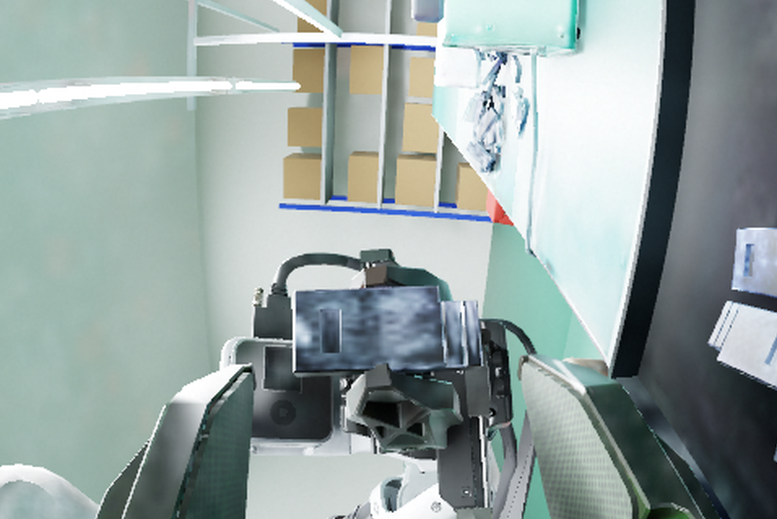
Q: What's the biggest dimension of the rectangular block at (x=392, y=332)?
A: 4.1 cm.
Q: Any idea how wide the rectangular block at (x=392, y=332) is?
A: 1.7 cm.
